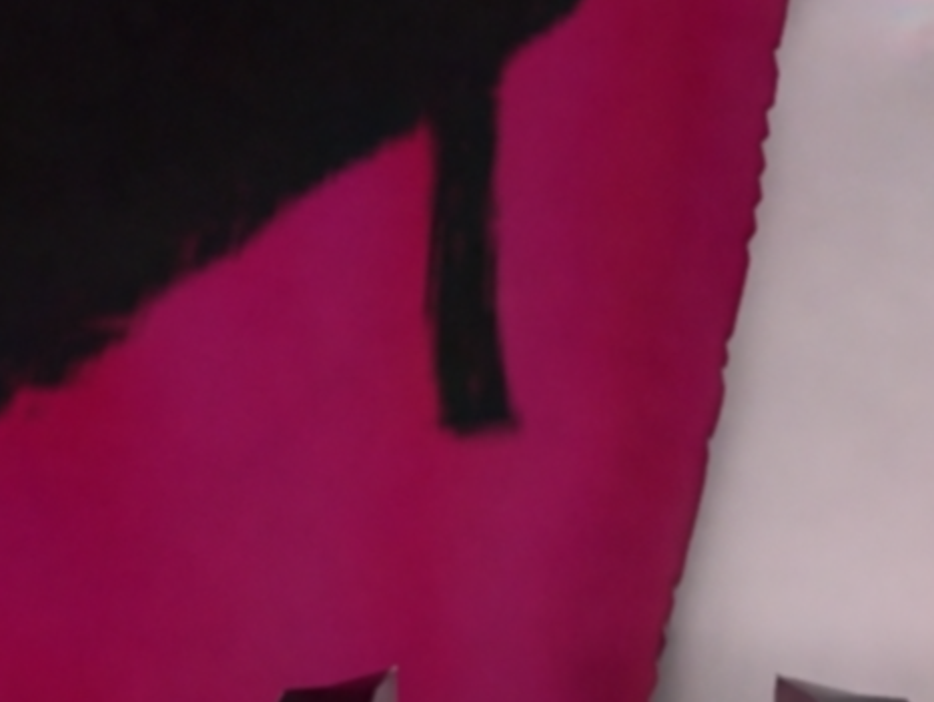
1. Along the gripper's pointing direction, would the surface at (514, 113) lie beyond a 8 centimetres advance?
Yes
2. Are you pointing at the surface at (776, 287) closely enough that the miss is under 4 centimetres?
No
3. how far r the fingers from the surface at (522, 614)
6.7 centimetres
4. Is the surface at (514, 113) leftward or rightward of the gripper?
Left
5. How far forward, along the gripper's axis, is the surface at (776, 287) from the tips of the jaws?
10.4 centimetres
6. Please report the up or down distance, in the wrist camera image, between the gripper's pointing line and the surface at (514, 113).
Up: 9.8 centimetres
